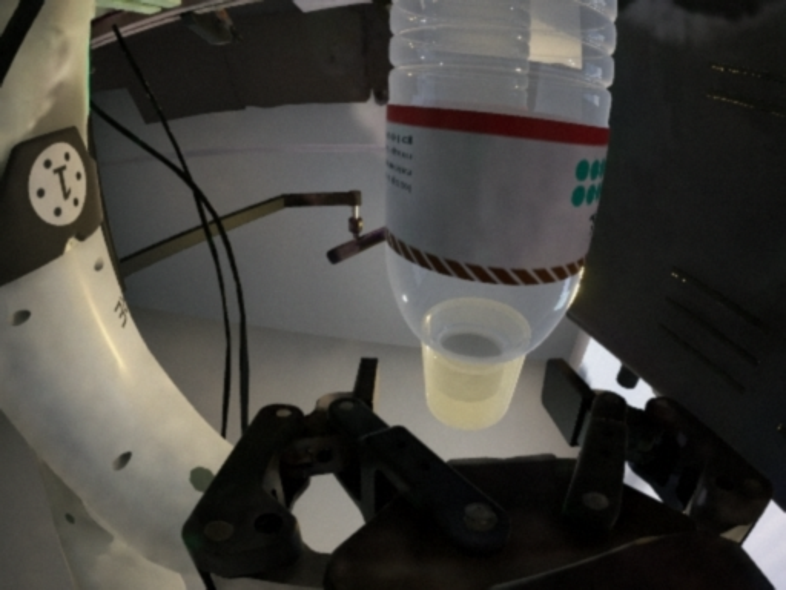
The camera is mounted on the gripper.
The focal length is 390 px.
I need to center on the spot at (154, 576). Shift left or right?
left
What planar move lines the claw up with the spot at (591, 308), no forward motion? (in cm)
right: 6.9, up: 2.5
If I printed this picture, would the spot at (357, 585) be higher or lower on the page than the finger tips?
lower
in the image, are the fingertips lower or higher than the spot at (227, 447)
higher
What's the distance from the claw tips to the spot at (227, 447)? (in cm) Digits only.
16.9
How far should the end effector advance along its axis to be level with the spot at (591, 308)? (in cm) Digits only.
1.6
